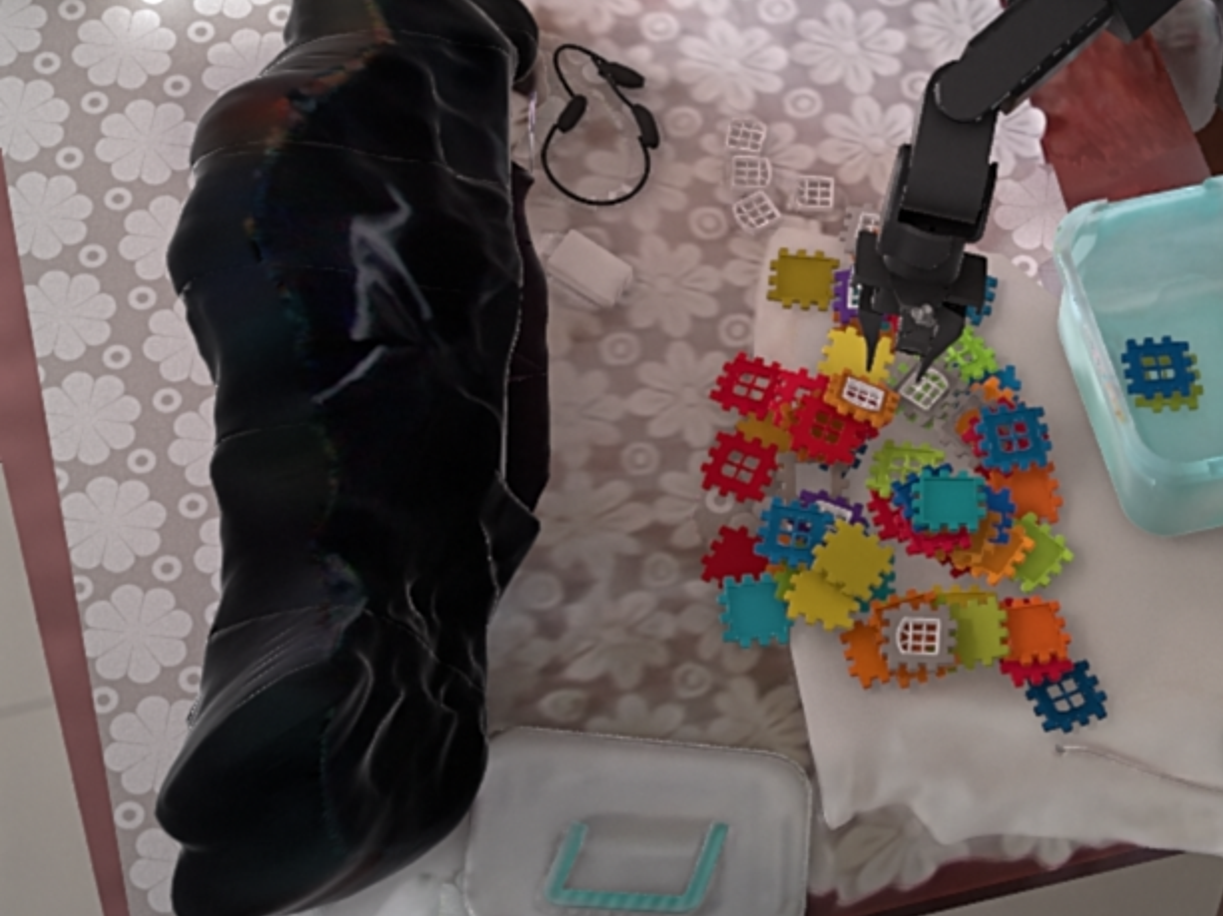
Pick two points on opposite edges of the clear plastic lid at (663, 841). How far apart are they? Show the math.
Physical size ~ 24.9 cm
Edges: (466, 829), (807, 851)
Size in the image = sqrt((807 - 466)**2 + (851 - 829)**2) = 342 px
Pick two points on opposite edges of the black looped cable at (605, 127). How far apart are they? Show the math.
Physical size ~ 8.5 cm
Edges: (556, 121), (660, 134)
Size in the image = sqrt((660 - 556)**2 + (134 - 121)**2) = 105 px
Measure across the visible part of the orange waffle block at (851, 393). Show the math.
Physical size ~ 5.7 cm
Edges: (828, 384), (895, 411)
Size in the image = sqrt((895 - 828)**2 + (411 - 384)**2) = 72 px
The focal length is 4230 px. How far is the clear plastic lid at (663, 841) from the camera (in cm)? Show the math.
Distance = focal length * physical size / size in the image = 4230 * 24.9 / 342 = 308.0 cm
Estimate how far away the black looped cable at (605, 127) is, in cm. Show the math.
Distance = focal length * physical size / size in the image = 4230 * 8.5 / 105 = 342.4 cm
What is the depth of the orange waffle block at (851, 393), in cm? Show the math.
Distance = focal length * physical size / size in the image = 4230 * 5.7 / 72 = 334.9 cm
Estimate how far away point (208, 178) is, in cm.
312.8
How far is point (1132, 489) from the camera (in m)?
3.223
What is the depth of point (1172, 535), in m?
3.251
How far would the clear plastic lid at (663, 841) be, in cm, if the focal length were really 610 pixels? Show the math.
Distance = focal length * physical size / size in the image = 610 * 24.9 / 342 = 44.4 cm
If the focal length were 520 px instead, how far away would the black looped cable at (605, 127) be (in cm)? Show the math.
Distance = focal length * physical size / size in the image = 520 * 8.5 / 105 = 42.1 cm
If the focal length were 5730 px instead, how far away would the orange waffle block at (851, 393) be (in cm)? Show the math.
Distance = focal length * physical size / size in the image = 5730 * 5.7 / 72 = 453.6 cm
